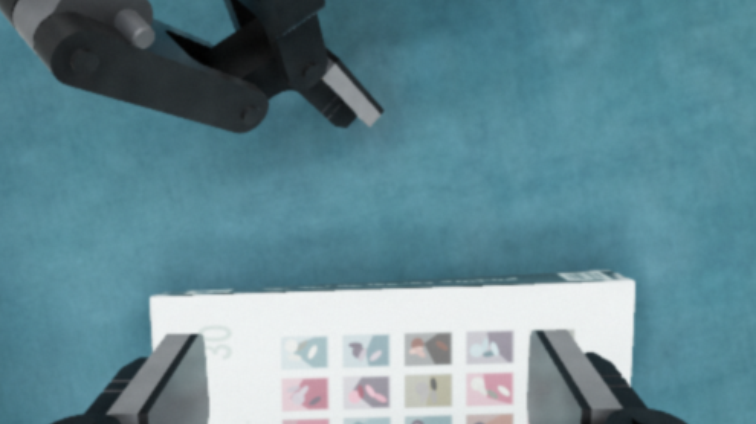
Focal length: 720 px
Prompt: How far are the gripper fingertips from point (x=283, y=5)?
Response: Something like 0.080 metres.

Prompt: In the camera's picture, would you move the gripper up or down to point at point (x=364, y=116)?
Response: Shift up.

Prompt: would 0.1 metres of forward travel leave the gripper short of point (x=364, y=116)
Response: No

